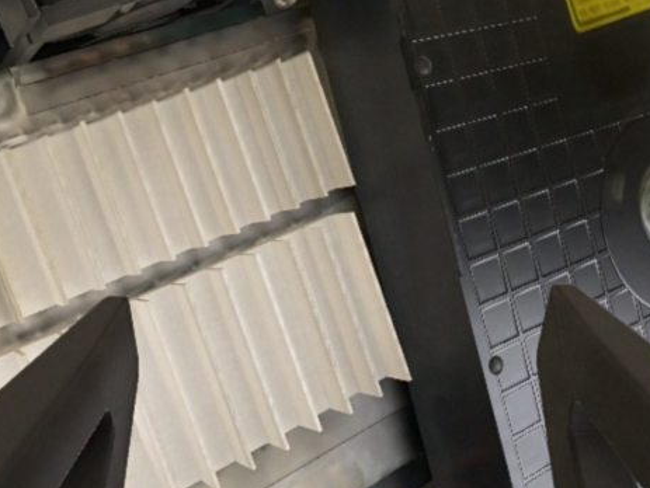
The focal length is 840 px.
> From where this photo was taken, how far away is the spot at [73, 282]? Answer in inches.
6.7 inches
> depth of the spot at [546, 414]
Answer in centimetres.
11.1 centimetres
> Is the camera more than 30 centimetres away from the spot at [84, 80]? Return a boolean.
False
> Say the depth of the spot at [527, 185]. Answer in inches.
7.6 inches
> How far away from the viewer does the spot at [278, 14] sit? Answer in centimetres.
20.2 centimetres
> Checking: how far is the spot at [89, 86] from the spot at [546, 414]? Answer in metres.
0.119 metres
